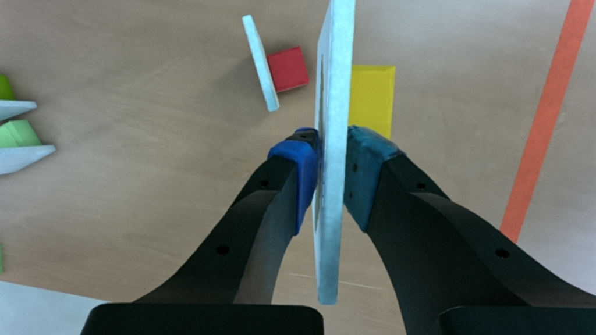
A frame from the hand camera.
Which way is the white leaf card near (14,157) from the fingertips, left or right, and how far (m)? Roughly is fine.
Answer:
I'd say 0.25 m left.
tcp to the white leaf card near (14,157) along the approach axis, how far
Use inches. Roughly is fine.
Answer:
About 5 in along the axis.
